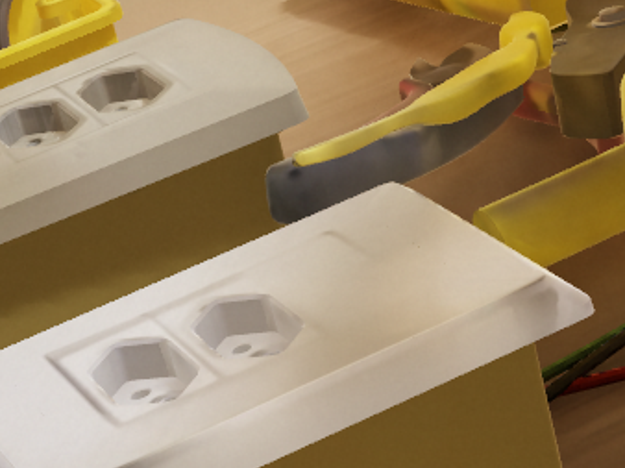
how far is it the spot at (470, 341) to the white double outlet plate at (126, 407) about 67 millimetres
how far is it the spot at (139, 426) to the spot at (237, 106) about 160 millimetres
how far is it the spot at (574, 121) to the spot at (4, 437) about 216 millimetres
